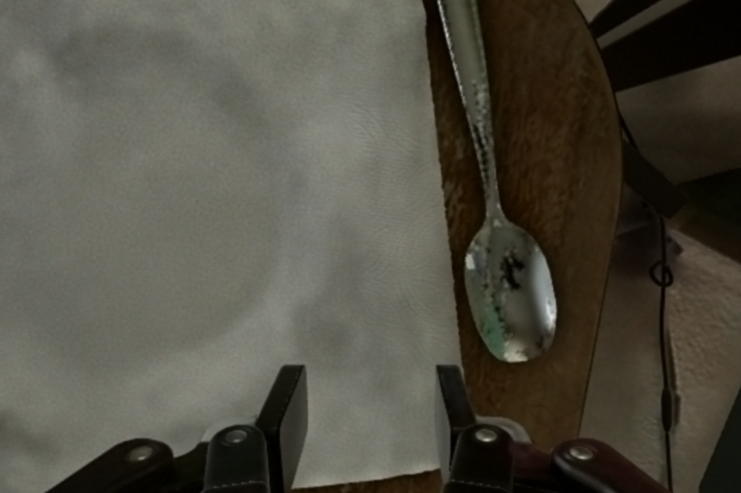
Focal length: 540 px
Compute the lateral displacement of the spot at [129, 347] from the center of the fingertips. Report lengths in cm. Use signs: + is left.
12.3

Relative to the TCP, is the silver spoon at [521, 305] off to the right? Return a boolean.
true

Estimate how far from the lens the silver spoon is. Report lengths in cm.
25.3

How far is the spot at [37, 173] from the end of the gripper fingers, in cm?
19.8

